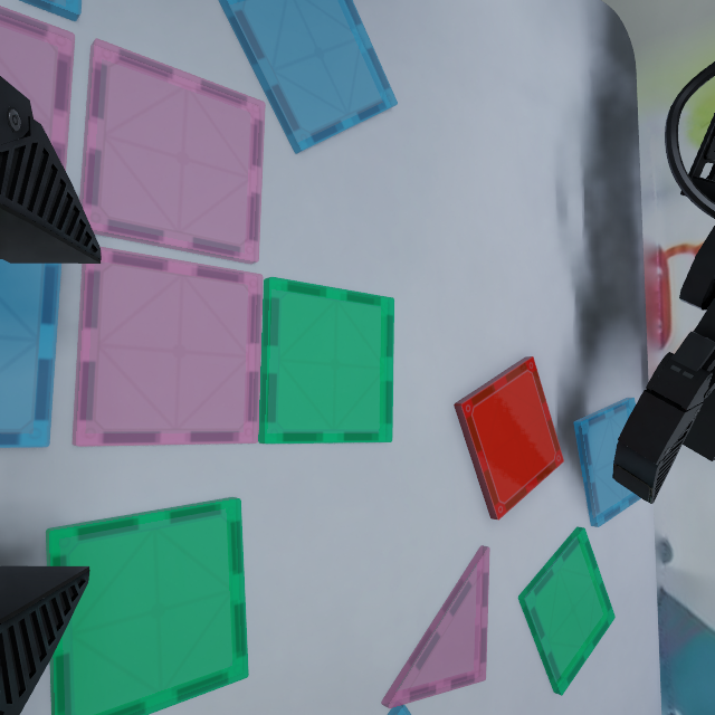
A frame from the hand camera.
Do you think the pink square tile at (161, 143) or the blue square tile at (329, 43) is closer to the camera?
The pink square tile.
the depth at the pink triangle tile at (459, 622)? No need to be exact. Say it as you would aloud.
Thirty-four centimetres.
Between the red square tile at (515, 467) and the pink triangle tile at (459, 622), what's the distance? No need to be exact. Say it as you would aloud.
Ten centimetres.
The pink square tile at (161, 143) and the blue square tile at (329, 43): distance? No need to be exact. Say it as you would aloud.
Eleven centimetres.
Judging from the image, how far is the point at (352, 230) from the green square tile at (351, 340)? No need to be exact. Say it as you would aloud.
Six centimetres.
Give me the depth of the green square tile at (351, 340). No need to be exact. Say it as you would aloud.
Thirty-one centimetres.
